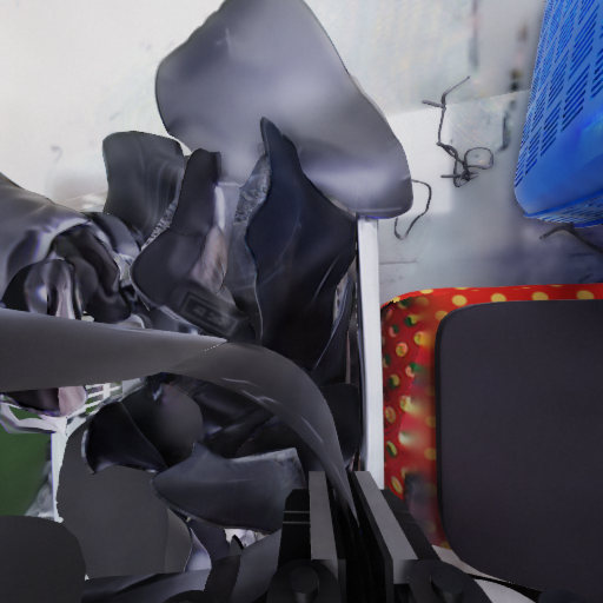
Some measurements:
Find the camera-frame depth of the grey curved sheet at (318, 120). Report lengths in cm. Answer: I'd say 22.9cm.
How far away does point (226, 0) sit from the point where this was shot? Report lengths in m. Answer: Somewhere near 0.229m.
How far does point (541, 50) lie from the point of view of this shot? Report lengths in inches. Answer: Around 14.6in.
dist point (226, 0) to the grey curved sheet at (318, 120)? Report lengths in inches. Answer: Best guess: 5.3in.
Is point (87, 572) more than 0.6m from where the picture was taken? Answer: No
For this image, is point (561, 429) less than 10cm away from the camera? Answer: No
